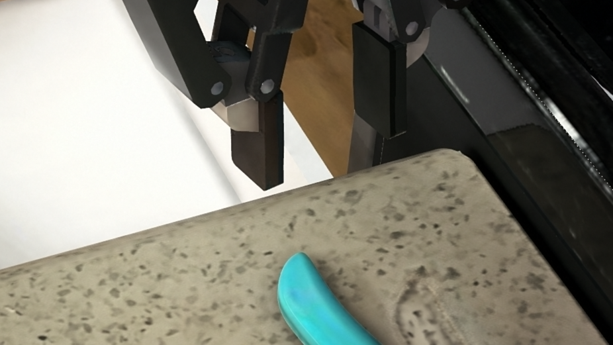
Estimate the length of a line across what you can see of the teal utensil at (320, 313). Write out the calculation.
Real span ≈ 2.1 cm
Edges: (296, 334), (337, 300)
Apparent span = √((337 − 296)² + (334 − 300)²) = 53 px
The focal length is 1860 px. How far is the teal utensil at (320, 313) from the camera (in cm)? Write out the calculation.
Distance = focal length × real span / apparent span = 1860 × 2.1 / 53 = 73.7 cm
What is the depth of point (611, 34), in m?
0.743
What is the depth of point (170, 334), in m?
0.683
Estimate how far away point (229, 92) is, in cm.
58.3
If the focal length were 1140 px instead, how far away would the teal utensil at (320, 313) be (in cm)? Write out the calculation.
Distance = focal length × real span / apparent span = 1140 × 2.1 / 53 = 45.2 cm
